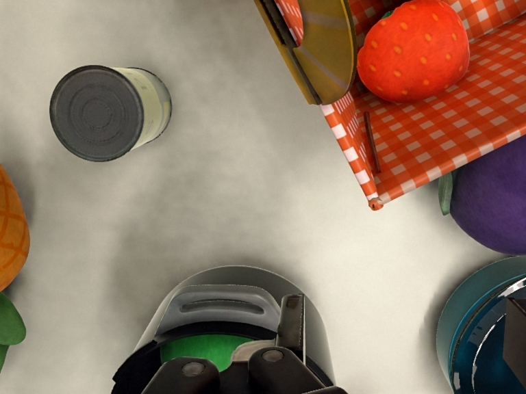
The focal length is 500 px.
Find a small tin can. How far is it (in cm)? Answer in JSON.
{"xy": [81, 101], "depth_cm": 22.7}
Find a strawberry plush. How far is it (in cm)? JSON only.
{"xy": [396, 58], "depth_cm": 22.5}
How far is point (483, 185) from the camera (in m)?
0.24
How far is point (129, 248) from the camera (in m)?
0.31
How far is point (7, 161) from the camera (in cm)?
29.7
